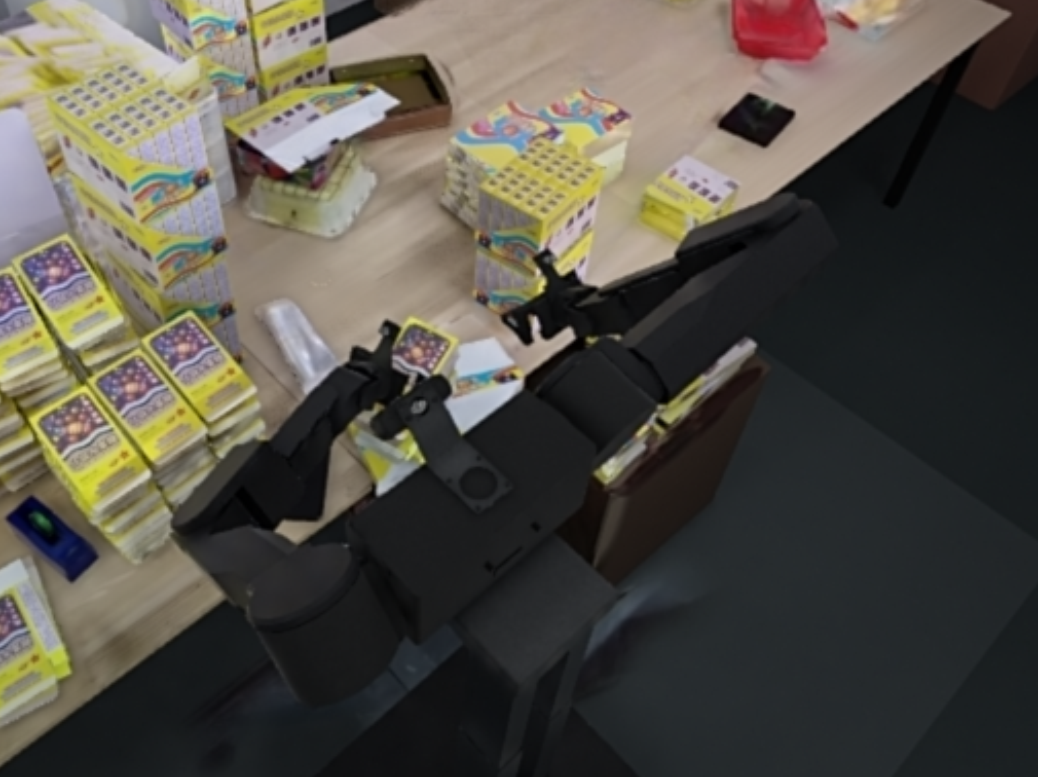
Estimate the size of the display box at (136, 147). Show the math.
Physical span: about 25.8 cm
Endpoints: (98, 70), (168, 210)
Apparent span = sqrt((168 - 98)^2 + (210 - 70)^2) = 157 px
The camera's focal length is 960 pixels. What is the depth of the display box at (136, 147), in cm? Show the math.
Depth = focal length * physical span / apparent span = 960 * 25.8 / 157 = 157.8 cm
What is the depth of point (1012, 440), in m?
2.653
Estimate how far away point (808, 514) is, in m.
2.496
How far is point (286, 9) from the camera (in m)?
2.302
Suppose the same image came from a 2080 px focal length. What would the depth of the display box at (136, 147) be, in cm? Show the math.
Depth = focal length * physical span / apparent span = 2080 * 25.8 / 157 = 341.8 cm
